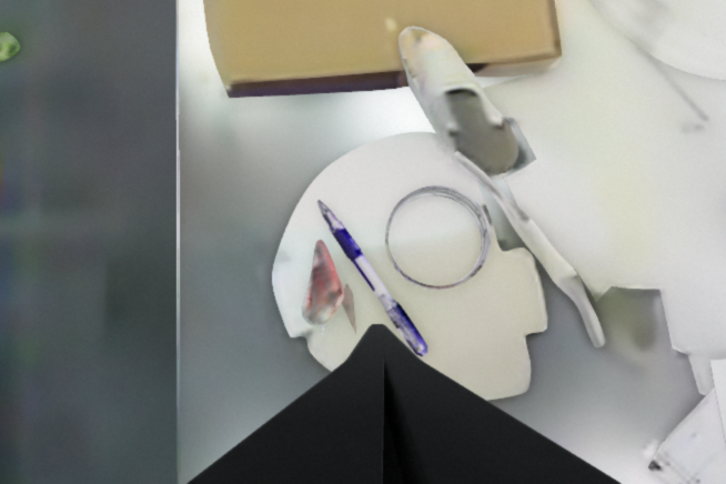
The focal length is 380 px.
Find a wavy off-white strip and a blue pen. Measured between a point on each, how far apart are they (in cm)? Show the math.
Wavy off-white strip: pixel (513, 212), depth ≈ 30.9 cm
Blue pen: pixel (355, 259), depth ≈ 30.4 cm
Offset in the image plane ≈ 13.4 cm
Depth offset = 30.9 − 30.4 = 0.5 cm
Total distance = √(offset in the image plane² + depth offset²) = √(13.4² + 0.5²) = 13.4 cm
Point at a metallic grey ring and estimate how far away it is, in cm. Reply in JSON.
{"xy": [410, 198], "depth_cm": 30.1}
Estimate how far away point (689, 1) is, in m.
0.29
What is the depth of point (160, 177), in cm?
114.4
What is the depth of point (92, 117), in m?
1.19
